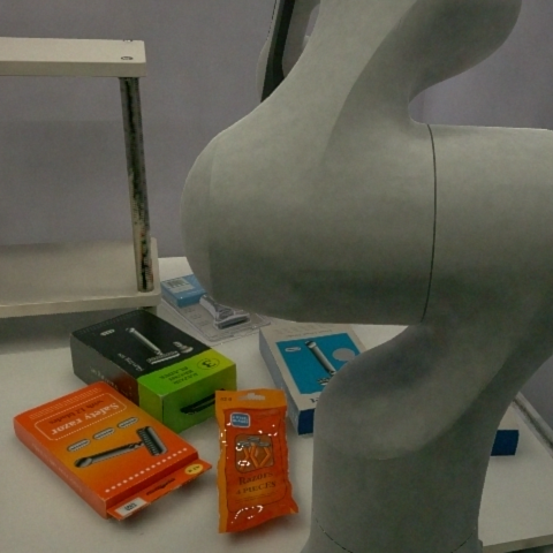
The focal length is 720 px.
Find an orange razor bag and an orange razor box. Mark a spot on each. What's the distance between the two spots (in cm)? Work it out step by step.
Orange razor bag: pixel (263, 434), depth ≈ 73.1 cm
Orange razor box: pixel (145, 462), depth ≈ 68.0 cm
Offset in the image plane ≈ 10.5 cm
Depth offset = 73.1 - 68.0 = 5.1 cm
Distance = √(offset in the image plane² + depth offset²) = √(10.5² + 5.1²) = 11.7 cm
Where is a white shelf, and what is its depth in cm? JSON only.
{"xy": [119, 286], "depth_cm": 92.9}
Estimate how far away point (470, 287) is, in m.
0.353
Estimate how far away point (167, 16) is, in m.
1.055
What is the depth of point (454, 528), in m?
0.427
